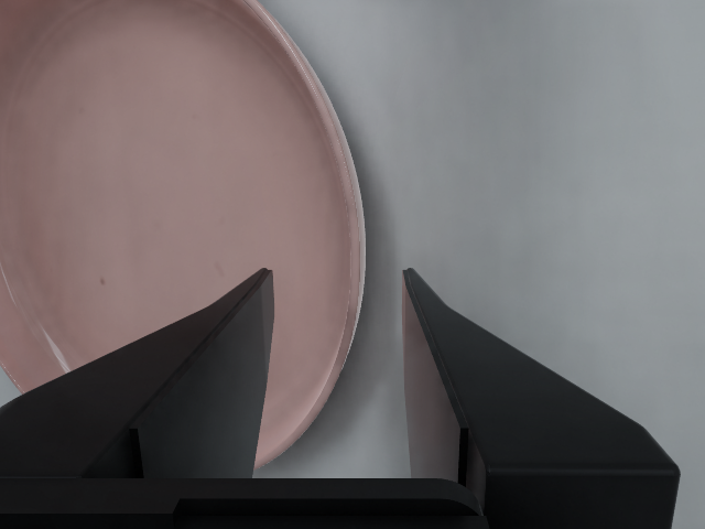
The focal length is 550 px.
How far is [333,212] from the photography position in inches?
7.29

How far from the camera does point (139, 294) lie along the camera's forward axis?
23.5 cm

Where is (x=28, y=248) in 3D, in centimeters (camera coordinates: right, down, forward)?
(-14.9, -0.7, 25.8)

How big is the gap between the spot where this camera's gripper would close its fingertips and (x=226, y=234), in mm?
89

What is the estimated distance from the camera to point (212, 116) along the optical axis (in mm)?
199

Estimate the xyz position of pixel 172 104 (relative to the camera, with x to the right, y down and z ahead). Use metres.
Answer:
(-0.066, -0.059, 0.205)

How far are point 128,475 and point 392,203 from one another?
0.432ft

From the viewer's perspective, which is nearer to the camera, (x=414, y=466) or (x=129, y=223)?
(x=414, y=466)

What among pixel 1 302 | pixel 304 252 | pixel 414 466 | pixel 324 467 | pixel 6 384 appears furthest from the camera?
pixel 6 384

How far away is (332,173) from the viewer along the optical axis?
18.1 cm

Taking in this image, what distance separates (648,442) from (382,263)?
13.3 cm

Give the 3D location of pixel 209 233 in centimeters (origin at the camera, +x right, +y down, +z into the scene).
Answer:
(-5.4, -1.2, 21.1)

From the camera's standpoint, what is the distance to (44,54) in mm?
225

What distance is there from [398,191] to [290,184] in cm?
3.8

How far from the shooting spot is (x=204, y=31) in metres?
0.192

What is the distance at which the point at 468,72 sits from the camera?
0.163 metres

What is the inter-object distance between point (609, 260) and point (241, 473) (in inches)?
4.59

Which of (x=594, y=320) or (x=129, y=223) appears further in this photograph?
(x=129, y=223)

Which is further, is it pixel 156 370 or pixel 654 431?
pixel 654 431

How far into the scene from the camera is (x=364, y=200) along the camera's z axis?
187 mm

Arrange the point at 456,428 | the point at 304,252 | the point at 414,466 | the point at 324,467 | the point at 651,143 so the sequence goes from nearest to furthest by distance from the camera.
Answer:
the point at 456,428 → the point at 414,466 → the point at 651,143 → the point at 304,252 → the point at 324,467

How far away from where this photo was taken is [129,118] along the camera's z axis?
0.216 m

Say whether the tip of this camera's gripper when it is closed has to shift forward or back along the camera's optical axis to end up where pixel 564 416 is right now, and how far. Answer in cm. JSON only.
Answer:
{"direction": "back", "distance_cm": 6.8}

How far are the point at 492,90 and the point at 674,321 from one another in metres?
0.085

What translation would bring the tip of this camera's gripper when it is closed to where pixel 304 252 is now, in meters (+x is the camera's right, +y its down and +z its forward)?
(-0.013, -0.011, 0.062)

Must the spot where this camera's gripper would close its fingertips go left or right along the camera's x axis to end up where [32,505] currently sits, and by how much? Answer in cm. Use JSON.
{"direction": "left", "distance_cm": 2.6}

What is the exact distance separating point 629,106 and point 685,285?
0.172 ft
